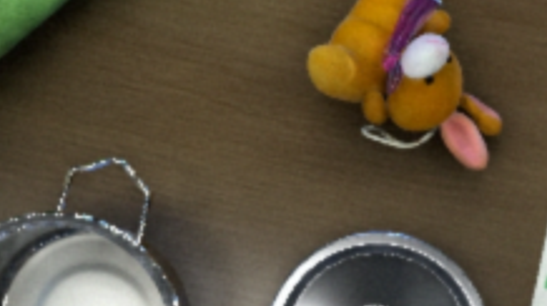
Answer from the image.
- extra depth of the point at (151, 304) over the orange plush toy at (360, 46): 3.0 cm
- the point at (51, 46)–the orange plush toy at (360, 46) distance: 13.8 cm
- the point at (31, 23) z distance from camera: 21.3 cm
